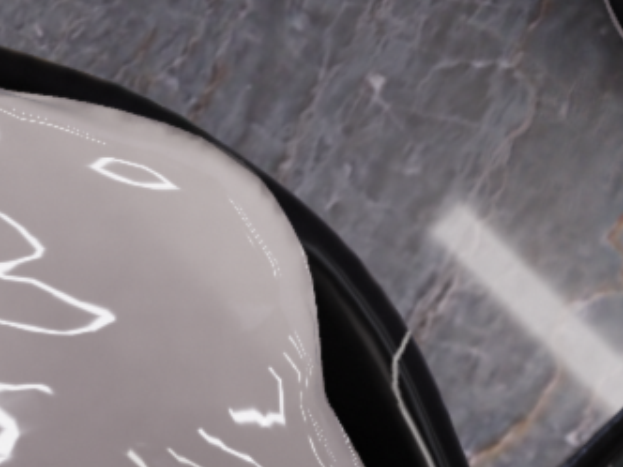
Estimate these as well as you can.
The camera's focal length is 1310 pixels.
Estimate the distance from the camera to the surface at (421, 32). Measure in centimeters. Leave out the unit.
41.8
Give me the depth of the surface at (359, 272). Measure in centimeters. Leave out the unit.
9.0
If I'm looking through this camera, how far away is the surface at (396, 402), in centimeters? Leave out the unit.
8.7
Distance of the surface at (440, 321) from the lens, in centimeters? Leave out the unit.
40.6
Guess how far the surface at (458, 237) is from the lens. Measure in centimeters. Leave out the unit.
41.0
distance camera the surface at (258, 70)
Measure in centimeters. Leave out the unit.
41.3
